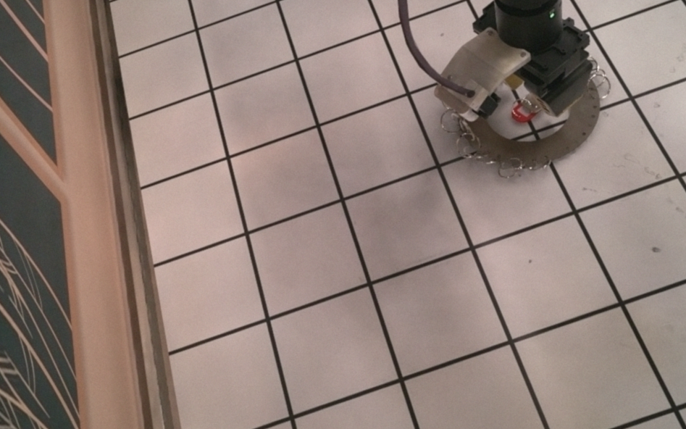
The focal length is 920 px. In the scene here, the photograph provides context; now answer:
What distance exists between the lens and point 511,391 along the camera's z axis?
76.4 cm

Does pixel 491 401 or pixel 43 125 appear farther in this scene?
pixel 43 125

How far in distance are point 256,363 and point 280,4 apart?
0.447 meters

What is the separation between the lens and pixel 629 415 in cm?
73.3

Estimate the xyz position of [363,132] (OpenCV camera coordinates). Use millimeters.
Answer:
(21, -85, 942)

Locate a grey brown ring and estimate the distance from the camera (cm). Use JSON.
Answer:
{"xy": [503, 148], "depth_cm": 88.9}

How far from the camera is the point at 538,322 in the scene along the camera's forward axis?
79.2cm

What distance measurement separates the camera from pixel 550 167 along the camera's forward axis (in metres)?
0.871

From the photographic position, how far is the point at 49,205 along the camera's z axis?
80.2cm

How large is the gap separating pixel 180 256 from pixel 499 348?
1.075 ft

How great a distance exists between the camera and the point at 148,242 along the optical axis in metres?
0.952

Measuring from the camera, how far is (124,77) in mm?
1059

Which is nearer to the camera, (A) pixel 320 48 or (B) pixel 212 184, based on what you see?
(B) pixel 212 184

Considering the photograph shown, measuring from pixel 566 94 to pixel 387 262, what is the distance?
0.738 ft

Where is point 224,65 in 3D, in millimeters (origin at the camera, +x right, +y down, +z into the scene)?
(-134, -168, 1034)

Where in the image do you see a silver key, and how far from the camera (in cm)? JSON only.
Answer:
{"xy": [526, 114], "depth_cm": 90.5}

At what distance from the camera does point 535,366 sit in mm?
771

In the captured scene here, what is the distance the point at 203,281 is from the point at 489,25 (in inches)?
14.30

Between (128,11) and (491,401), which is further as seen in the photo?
(128,11)
